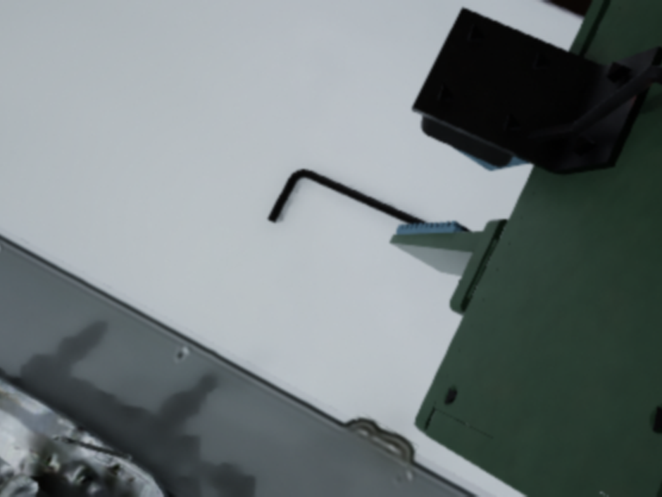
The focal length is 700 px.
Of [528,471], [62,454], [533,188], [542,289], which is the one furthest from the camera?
[62,454]

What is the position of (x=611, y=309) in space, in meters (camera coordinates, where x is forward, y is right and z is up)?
(0.117, 0.047, -0.010)

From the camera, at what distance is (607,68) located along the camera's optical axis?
154 millimetres

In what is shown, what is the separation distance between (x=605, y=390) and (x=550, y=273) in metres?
0.034

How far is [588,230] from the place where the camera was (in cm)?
13.4

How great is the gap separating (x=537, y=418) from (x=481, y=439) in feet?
0.048

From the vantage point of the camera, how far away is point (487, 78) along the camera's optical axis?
15.7 centimetres

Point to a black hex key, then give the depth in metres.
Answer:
(331, 185), 0.329 metres

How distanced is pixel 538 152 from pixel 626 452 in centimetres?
7.4

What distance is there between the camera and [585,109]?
153 millimetres

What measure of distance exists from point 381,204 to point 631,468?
23.2 cm

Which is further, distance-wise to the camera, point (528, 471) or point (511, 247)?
point (511, 247)

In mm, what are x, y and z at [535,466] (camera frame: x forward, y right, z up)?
(115, 34, -36)

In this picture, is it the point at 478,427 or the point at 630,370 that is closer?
the point at 630,370

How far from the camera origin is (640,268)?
0.116 metres

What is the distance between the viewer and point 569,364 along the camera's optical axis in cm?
12.0

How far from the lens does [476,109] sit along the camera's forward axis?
156mm

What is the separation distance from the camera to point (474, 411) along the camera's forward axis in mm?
138
